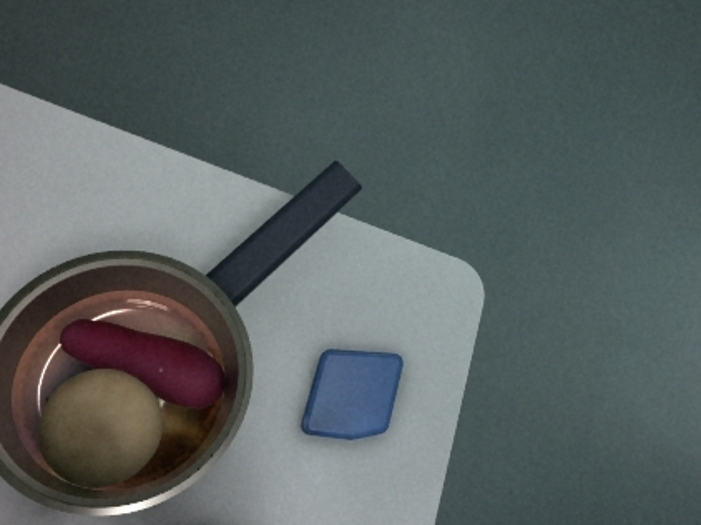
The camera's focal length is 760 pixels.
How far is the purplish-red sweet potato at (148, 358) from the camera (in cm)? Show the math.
True size ≈ 11.5 cm
Edge pixels: (70, 322), (222, 393)
Apparent size = √((222 - 70)² + (393 - 322)²) = 168 px
Depth = focal length × true size / apparent size = 760 × 11.5 / 168 = 52.0 cm
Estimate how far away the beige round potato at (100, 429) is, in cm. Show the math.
True size ≈ 7.7 cm
Edge pixels: (58, 387), (141, 470)
Apparent size = √((141 - 58)² + (470 - 387)²) = 117 px
Depth = focal length × true size / apparent size = 760 × 7.7 / 117 = 50.0 cm
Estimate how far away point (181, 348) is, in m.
0.543
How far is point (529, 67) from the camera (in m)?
1.726
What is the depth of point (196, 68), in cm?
144.4
